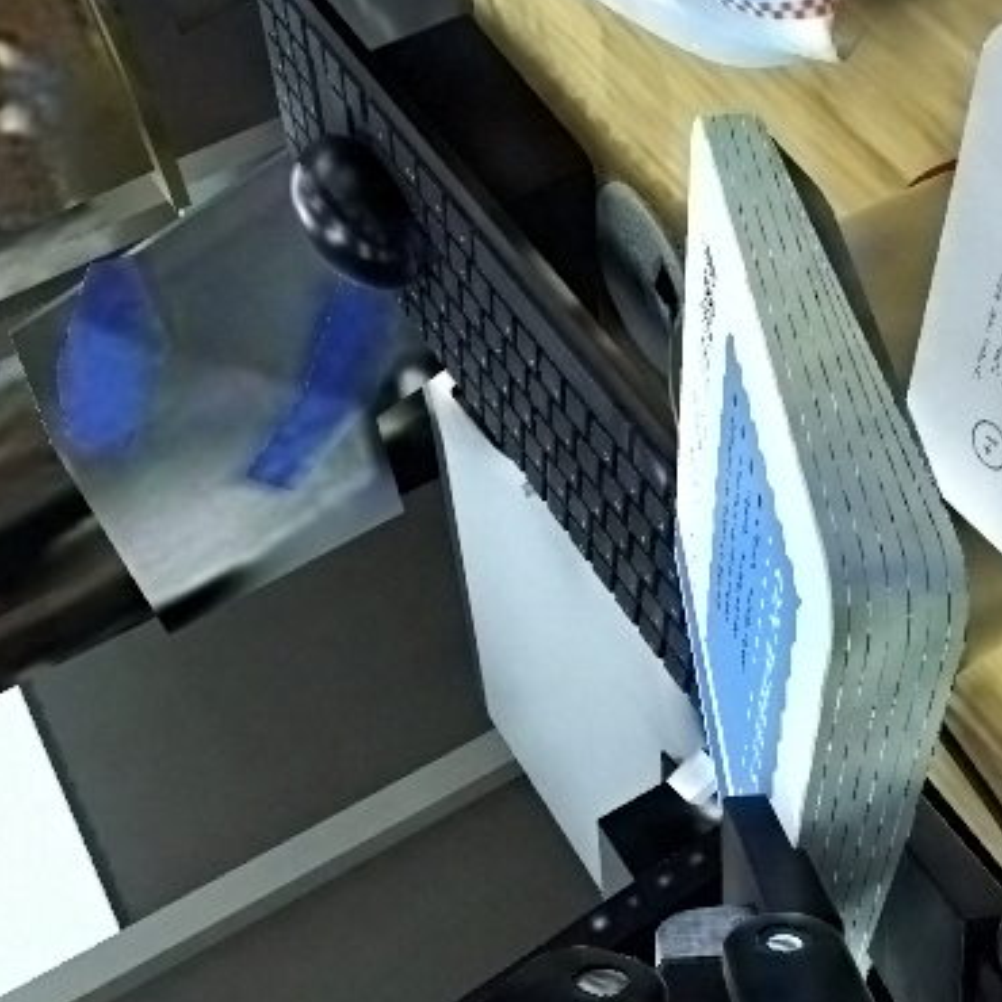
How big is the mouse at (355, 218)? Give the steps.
Actual span ≈ 8.0 cm
Opposite edges: (315, 138), (391, 289)
Span in the image = sqrt((391 - 315)^2 + (289 - 138)^2) = 169 px
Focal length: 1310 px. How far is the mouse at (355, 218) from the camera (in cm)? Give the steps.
Distance = focal length * actual span / span in the image = 1310 * 8.0 / 169 = 62.0 cm
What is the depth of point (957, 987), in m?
0.14
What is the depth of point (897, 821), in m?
0.15
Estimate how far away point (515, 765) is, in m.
1.92
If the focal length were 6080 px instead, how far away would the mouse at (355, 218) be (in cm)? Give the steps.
Distance = focal length * actual span / span in the image = 6080 * 8.0 / 169 = 287.8 cm
